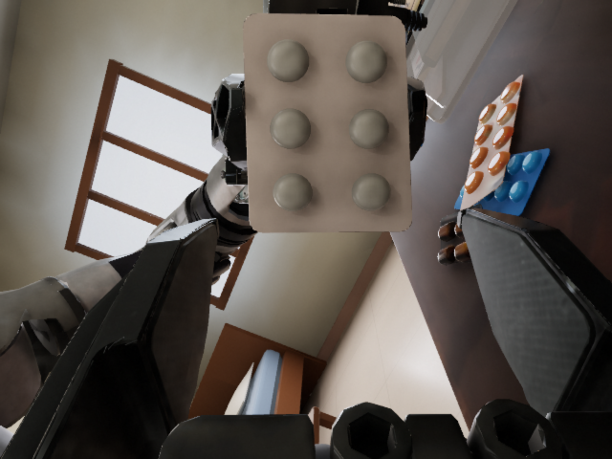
Q1. What depth does the camera see the orange pill blister pack at pixel (488, 165) at? [cm] Roughly is fine.
A1. 28 centimetres.

Q2. What depth does the camera see pixel (539, 360) at? [cm] Roughly is fine.
A2. 7 centimetres.

Q3. What depth does the camera see pixel (558, 89) at? [cm] Roughly is fine.
A3. 26 centimetres.

Q4. What depth does the camera see pixel (526, 297) at? [cm] Roughly is fine.
A4. 8 centimetres.

